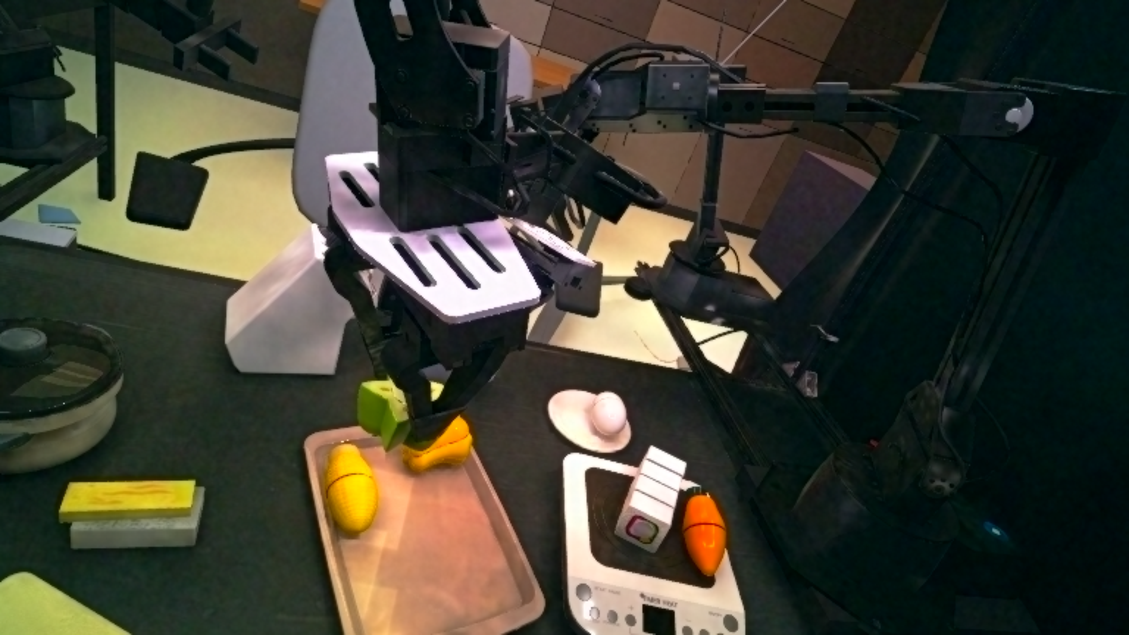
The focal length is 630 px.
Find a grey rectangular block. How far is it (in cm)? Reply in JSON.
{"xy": [184, 529], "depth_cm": 42.7}
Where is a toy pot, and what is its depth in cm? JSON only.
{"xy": [71, 427], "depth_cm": 44.2}
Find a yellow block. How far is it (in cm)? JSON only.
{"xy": [134, 500], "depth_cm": 42.0}
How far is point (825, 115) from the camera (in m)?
0.47
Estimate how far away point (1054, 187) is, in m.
0.45
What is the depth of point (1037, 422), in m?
0.66
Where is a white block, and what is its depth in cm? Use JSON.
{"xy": [299, 321], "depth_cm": 58.2}
